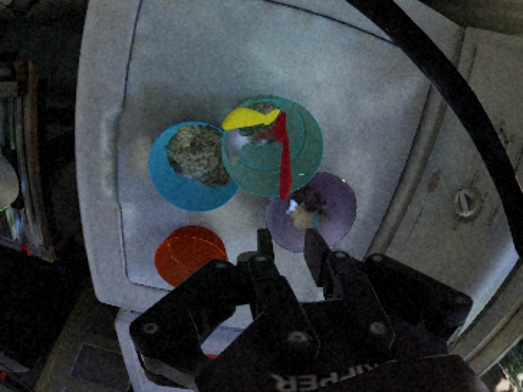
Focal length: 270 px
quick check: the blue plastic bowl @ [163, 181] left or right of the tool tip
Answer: Easy: left.
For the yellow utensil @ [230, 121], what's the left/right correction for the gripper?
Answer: For the yellow utensil @ [230, 121]: 3.5cm left.
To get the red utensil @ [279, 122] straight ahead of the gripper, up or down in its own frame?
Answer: Go up.
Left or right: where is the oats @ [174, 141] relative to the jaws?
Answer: Left, no doubt.
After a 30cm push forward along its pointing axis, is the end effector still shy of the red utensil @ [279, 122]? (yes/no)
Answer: No
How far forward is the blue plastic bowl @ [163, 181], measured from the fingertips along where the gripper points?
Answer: About 19.2cm along the axis.
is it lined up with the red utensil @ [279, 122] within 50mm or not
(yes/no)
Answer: No
